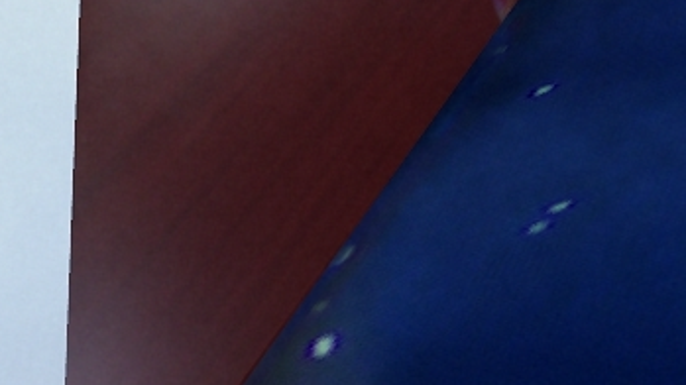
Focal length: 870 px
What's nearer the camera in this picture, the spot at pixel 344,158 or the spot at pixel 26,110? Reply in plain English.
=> Pretty sure it's the spot at pixel 26,110.
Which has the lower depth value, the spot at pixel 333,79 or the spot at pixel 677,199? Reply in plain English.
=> Pretty sure it's the spot at pixel 677,199.
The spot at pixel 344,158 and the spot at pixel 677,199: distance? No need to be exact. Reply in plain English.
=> It comes to 4 inches.
